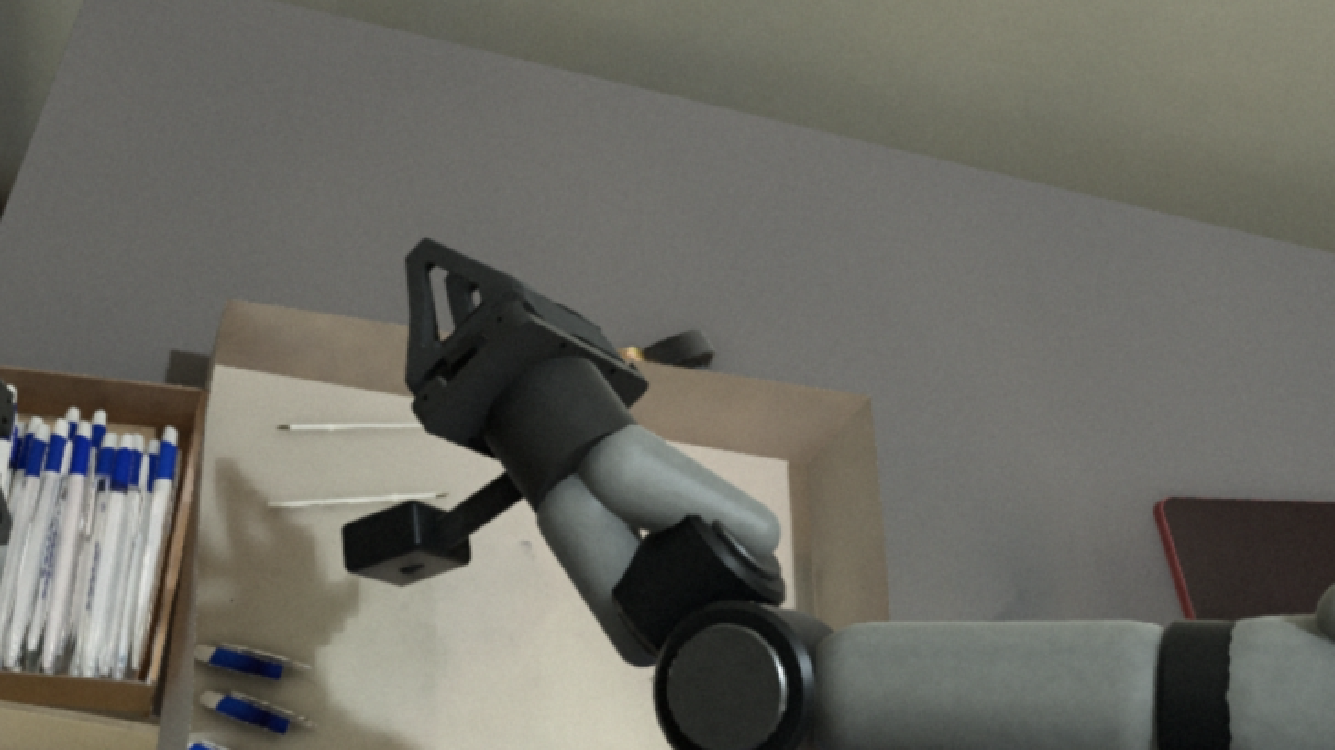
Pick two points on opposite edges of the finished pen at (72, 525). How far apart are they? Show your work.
Actual size ≈ 13.6 cm
Opposite edges: (50, 669), (88, 423)
Size in the image = √((88 - 50)² + (669 - 423)²) = 249 px
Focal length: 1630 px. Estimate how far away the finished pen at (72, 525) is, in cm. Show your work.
Depth = focal length · actual size / size in the image = 1630 · 13.6 / 249 = 89.0 cm
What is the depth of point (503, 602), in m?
0.950
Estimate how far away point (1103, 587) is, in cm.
106.3
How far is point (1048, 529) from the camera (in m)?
1.077
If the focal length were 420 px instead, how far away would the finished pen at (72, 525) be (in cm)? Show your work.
Depth = focal length · actual size / size in the image = 420 · 13.6 / 249 = 22.9 cm
